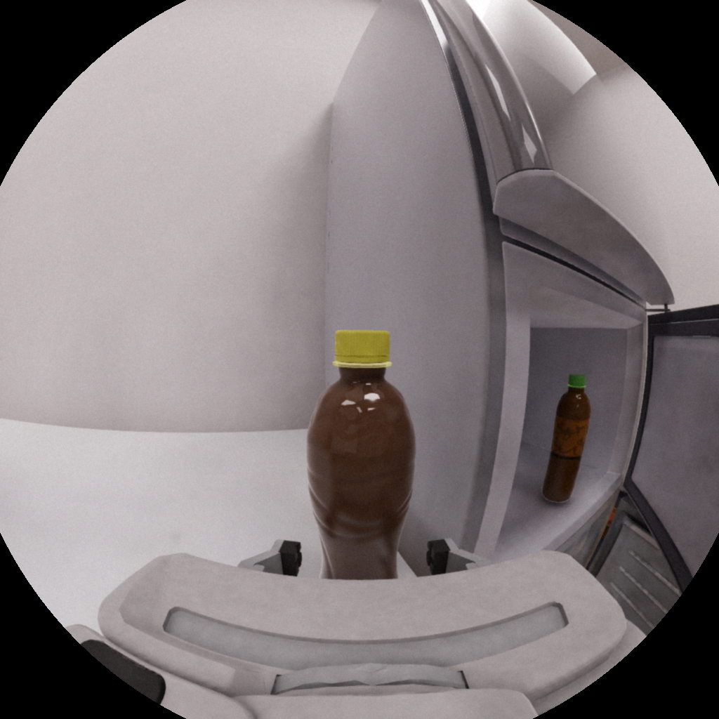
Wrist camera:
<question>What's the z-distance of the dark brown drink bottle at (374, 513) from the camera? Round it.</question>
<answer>About 13 centimetres from the camera.</answer>
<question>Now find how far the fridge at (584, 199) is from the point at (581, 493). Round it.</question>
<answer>50 centimetres</answer>
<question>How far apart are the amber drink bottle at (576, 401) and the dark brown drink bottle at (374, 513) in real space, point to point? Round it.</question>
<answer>About 37 centimetres, straight-line.</answer>
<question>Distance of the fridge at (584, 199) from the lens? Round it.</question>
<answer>10 centimetres or so.</answer>
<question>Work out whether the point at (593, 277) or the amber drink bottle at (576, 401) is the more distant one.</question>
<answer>The amber drink bottle at (576, 401) is farther.</answer>
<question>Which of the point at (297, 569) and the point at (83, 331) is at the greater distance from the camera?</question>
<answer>The point at (83, 331) is more distant.</answer>
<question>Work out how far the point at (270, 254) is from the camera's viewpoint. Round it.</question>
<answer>Roughly 60 centimetres.</answer>
